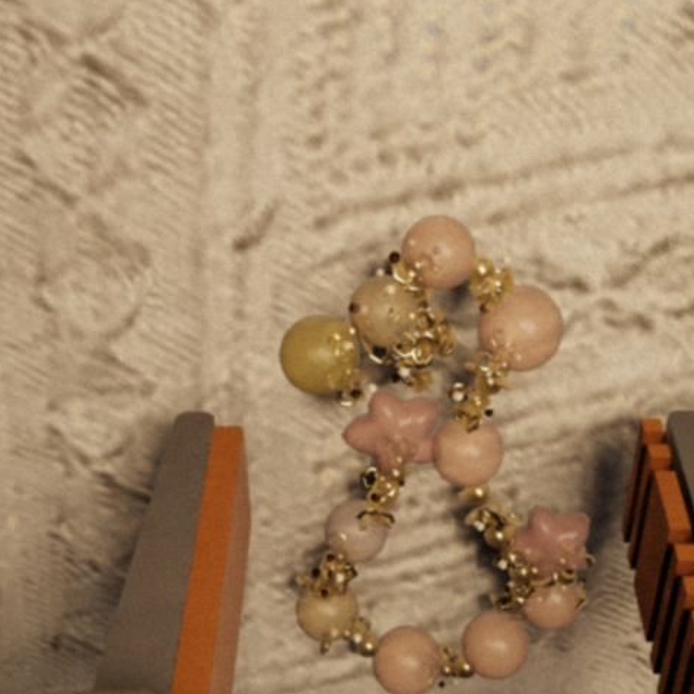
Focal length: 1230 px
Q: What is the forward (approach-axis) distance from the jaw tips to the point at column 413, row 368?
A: 8 millimeters
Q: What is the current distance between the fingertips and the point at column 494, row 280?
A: 22 millimeters
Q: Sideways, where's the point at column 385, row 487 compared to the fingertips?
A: 6 millimeters to the left
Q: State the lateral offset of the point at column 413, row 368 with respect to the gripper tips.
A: 3 millimeters to the left
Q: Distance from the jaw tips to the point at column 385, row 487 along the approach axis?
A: 5 millimeters
